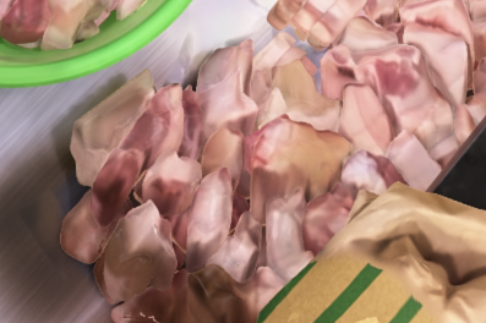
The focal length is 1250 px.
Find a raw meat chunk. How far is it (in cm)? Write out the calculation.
Location: (70, 0)
Edge pixels: (49, 4), (107, 5)
Span in the image = √((107 − 49)² + (5 − 4)²) = 58 px
Actual span ≈ 4.7 cm
Distance from the camera = focal length × actual span / span in the image = 1250 × 4.7 / 58 = 101.3 cm
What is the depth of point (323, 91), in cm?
103.6
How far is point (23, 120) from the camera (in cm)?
105.1
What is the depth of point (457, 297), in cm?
78.1
